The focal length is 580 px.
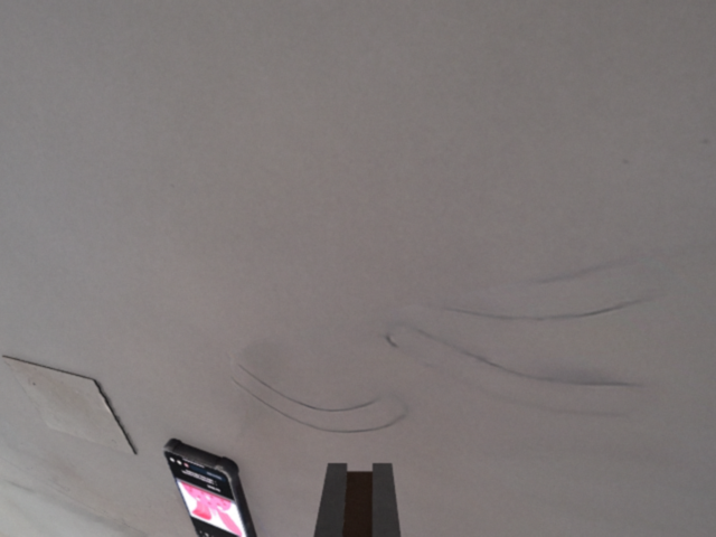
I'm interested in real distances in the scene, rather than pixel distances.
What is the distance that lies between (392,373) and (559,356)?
113mm

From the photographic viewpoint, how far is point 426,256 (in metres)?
0.319

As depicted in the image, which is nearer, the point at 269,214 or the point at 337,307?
the point at 269,214

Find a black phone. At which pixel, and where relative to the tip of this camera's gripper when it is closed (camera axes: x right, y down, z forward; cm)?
(216, 476), offset (-13.4, 15.1, 44.2)

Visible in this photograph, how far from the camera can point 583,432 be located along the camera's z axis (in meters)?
0.347

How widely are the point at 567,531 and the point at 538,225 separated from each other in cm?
25.1

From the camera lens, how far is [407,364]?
1.234 feet

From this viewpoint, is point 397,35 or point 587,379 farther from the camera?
point 587,379

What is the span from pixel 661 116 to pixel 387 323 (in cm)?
19.3

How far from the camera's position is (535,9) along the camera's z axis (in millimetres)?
227

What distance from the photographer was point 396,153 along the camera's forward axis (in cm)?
29.0

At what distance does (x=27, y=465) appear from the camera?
81.4 cm

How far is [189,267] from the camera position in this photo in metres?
0.411

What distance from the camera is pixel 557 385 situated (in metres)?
0.334

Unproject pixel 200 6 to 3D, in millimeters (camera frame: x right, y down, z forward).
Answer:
(-77, -128, 288)

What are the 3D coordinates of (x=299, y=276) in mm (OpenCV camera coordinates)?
(-37, 5, 371)

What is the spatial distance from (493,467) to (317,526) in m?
0.333

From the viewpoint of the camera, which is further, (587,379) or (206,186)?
(206,186)
